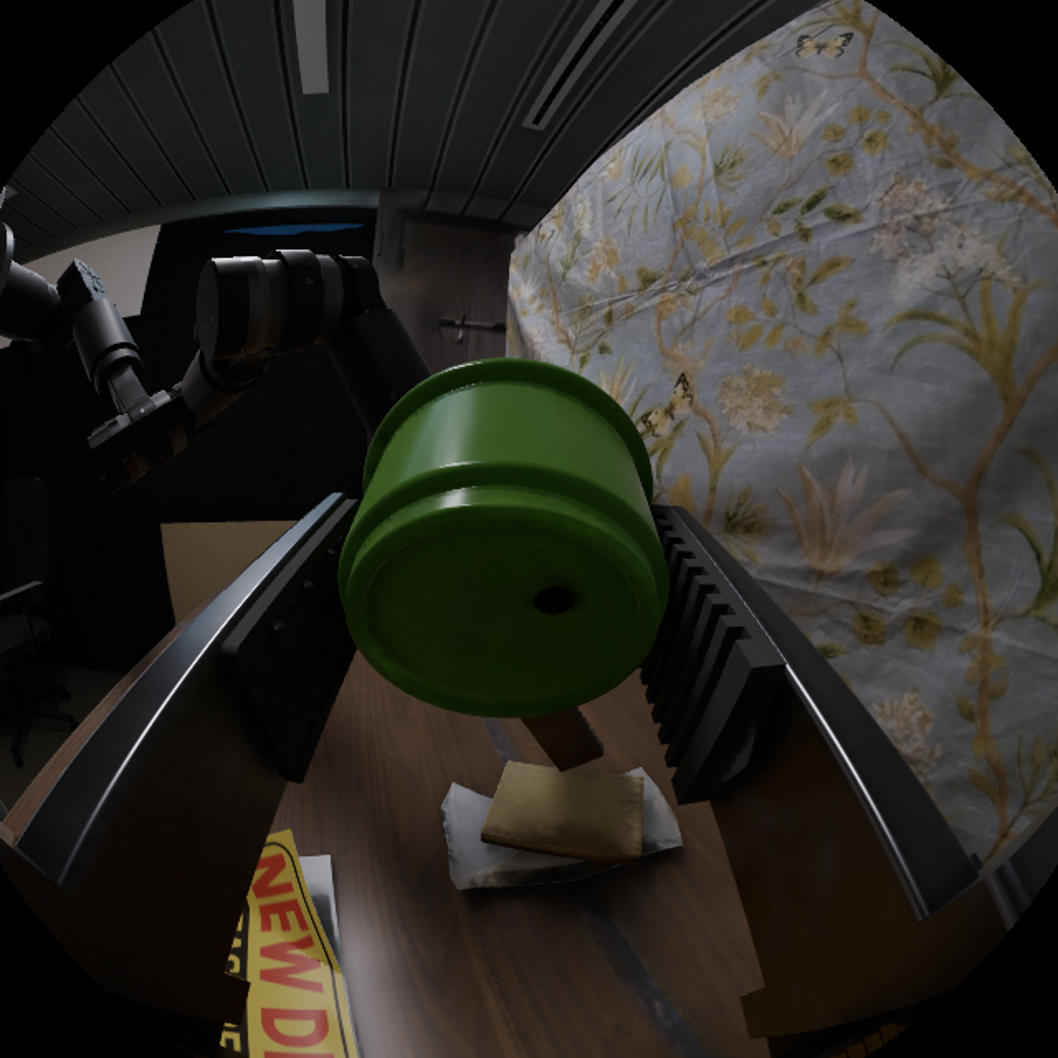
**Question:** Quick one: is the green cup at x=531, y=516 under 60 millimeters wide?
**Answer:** Yes

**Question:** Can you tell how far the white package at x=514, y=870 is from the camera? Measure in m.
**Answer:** 0.205 meters or so.

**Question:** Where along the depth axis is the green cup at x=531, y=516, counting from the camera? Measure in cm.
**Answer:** Around 3.9 centimeters.

